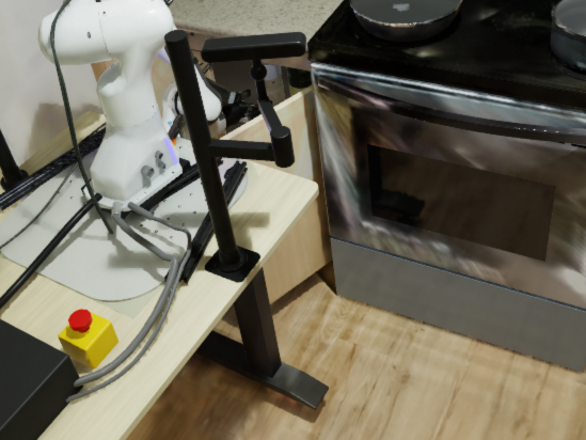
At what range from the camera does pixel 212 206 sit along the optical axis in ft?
4.54

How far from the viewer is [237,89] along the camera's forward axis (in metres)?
2.49

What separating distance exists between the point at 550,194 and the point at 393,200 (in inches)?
16.16

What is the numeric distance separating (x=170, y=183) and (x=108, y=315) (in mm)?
328

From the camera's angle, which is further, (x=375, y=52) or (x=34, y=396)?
(x=375, y=52)

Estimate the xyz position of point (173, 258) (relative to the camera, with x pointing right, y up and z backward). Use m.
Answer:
(-0.220, -0.071, -1.432)

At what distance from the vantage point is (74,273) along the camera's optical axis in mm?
1527

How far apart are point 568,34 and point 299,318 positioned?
47.08 inches

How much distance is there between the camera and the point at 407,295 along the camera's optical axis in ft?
7.45

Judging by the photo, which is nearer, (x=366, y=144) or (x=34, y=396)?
(x=34, y=396)

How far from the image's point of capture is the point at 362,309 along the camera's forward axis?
7.855 ft

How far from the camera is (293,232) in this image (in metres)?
2.22

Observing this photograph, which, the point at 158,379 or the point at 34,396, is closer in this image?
the point at 34,396

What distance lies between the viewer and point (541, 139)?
1.62 m

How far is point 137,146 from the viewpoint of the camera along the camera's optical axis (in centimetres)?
157.5

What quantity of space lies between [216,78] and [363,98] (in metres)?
0.90

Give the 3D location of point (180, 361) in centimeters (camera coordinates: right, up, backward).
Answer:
(-19.4, -24.3, -136.1)
